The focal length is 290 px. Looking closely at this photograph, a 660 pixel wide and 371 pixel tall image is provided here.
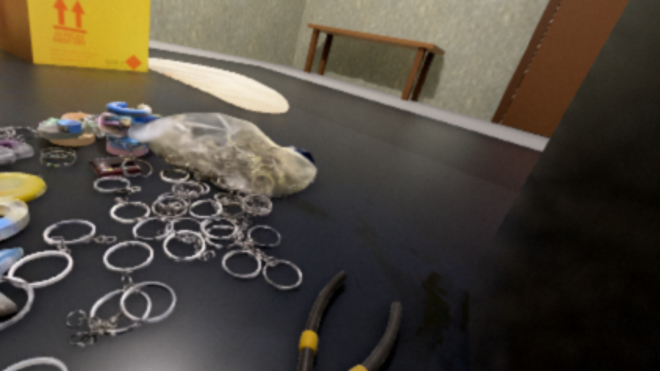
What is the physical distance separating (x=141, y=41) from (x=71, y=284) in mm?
821

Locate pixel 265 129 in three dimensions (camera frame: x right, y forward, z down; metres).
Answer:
(-0.135, 0.545, -0.112)

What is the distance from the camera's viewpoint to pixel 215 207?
252 millimetres

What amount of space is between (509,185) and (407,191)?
1.041ft

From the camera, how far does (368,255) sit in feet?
0.87

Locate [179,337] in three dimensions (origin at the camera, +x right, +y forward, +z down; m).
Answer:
(-0.080, 0.144, 0.077)

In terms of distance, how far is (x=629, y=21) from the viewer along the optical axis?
0.483ft

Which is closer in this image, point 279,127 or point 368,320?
point 368,320

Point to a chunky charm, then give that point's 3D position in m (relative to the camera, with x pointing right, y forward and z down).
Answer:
[44,132], at (-0.294, 0.254, -0.055)

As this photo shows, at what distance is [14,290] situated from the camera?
13.3 centimetres

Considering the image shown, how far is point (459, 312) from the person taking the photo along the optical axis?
23.5cm

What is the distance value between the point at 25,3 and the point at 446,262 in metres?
0.87

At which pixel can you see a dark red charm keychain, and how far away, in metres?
(118, 163), 0.262 metres

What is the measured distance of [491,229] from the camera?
15.87 inches

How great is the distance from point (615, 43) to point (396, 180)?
1.084 ft

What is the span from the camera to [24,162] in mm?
228

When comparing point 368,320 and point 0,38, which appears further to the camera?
point 0,38

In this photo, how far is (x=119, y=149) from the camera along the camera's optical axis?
282 mm

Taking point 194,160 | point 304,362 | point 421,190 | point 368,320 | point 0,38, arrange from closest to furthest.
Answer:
1. point 304,362
2. point 368,320
3. point 194,160
4. point 421,190
5. point 0,38
